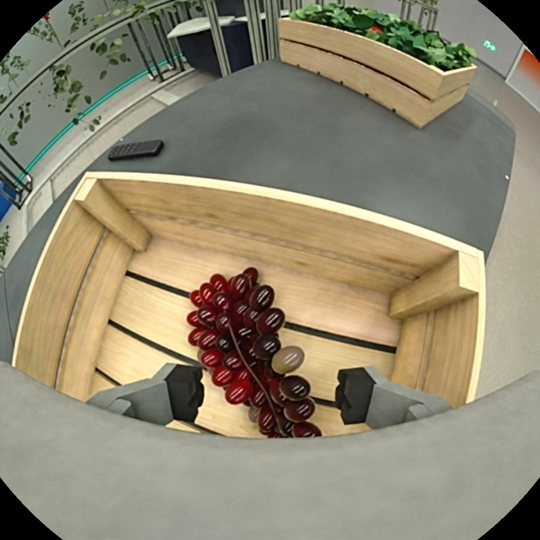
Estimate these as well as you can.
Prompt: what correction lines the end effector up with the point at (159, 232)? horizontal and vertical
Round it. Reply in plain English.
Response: Roughly 0.14m to the left and 0.08m up.

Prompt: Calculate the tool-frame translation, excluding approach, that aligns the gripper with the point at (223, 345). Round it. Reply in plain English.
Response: It's 0.04m to the left and 0.03m down.

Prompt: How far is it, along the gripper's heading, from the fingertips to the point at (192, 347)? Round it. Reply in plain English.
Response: Roughly 0.15m ahead of the tips.

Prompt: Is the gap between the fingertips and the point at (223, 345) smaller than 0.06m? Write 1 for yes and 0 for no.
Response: 0

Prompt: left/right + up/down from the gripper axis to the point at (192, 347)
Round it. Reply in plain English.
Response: Move the gripper 0.09m to the left and 0.05m down.

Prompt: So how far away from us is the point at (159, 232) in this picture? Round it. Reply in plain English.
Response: 0.27m, roughly.

